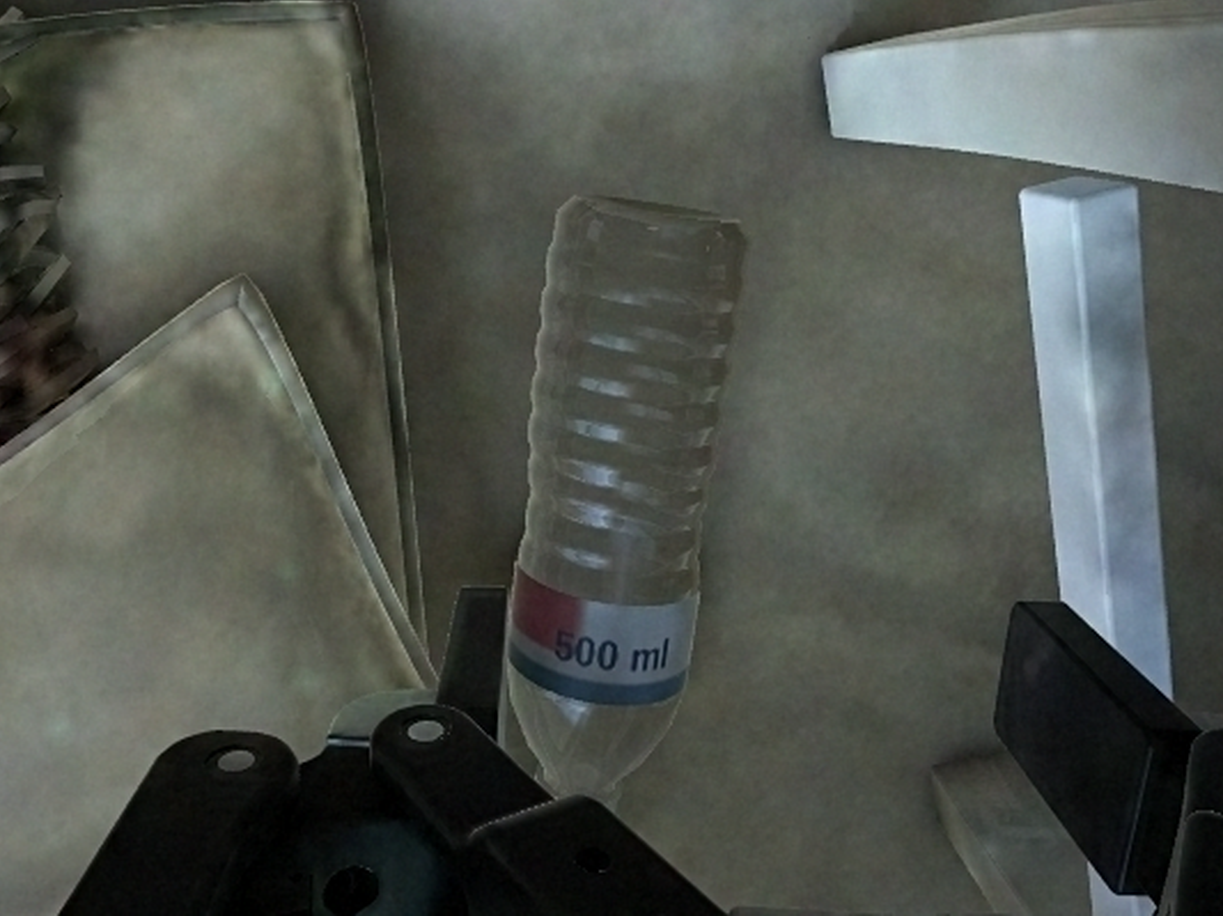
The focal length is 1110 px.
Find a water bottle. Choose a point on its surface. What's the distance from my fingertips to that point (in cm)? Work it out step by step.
Where the fingertips would meet: at (740, 631), depth ~ 16.9 cm
Water bottle: at (636, 499), depth ~ 32.7 cm
Forward = object depth - fingertip depth = 32.7 - 16.9 = 15.8 cm
Right of the fingertips ~ 0.2 cm
Down from the fingertips ~ -1.4 cm
Total distance = sqrt(forward**2 + right**2 + down**2) = sqrt(15.8**2 + 0.2**2 + (-1.4)**2) = 15.9 cm
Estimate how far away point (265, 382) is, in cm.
25.5
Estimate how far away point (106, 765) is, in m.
0.226
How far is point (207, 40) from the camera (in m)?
0.295
